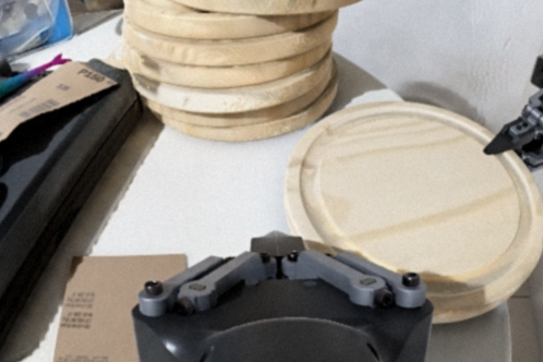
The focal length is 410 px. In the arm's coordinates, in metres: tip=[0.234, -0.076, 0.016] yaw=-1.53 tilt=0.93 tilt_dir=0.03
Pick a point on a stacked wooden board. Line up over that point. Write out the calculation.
Stacked wooden board: pixel (308, 35)
Spot straight below the gripper: (273, 275)
Offset right in the image: about 0.031 m
Offset up in the image: about 0.155 m
Image right, in the arm's axes = (cos(yaw), sin(yaw)) = (cos(-1.53), sin(-1.53)) = (0.041, -0.999)
Image up, in the arm's axes = (-sin(yaw), cos(yaw)) = (0.999, 0.041)
Move = offset right * image right + offset up * image up = 0.031 * (0.041, -0.999) + 0.155 * (0.999, 0.041) = (0.156, -0.025) m
Goal = tip + move = (0.234, -0.076) + (0.156, -0.025) = (0.390, -0.101) m
Length of the move = sqrt(0.156^2 + (-0.025)^2) = 0.158 m
Already lined up (within 0.02 m)? 0.158 >= 0.02, so no
